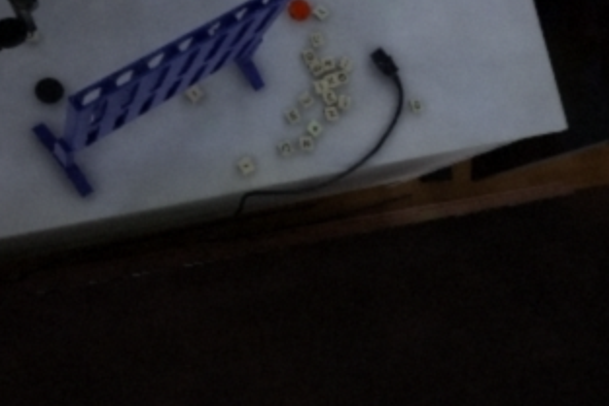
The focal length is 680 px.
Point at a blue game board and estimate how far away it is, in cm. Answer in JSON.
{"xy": [164, 80], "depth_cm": 71.9}
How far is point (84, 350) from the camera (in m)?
1.34
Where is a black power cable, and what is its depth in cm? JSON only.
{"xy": [382, 65], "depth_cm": 102.7}
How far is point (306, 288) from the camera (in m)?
1.57
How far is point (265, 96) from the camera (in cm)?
95.4
